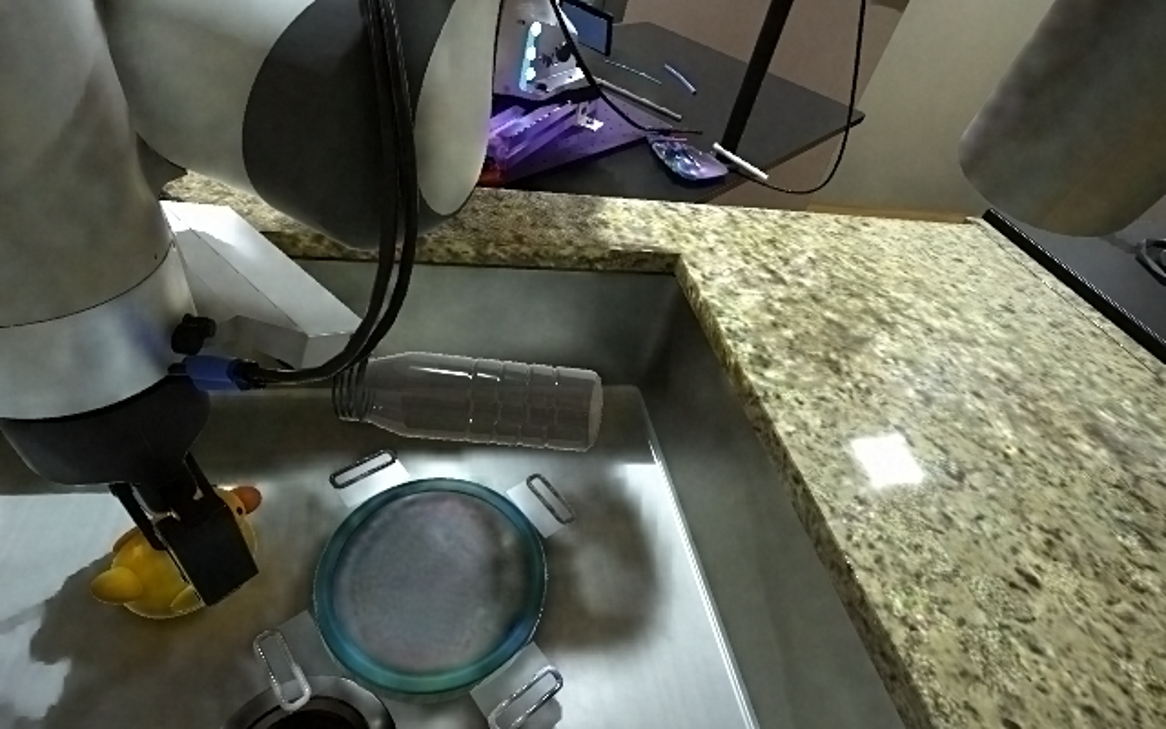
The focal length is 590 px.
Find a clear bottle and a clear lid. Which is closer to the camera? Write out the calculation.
Clear bottle: pixel (436, 401), depth ≈ 44.7 cm
Clear lid: pixel (388, 600), depth ≈ 37.6 cm
Depths: 37.6 < 44.7
Answer: clear lid
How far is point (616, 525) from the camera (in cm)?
46.4
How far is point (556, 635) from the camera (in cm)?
39.5
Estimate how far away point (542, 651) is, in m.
0.386
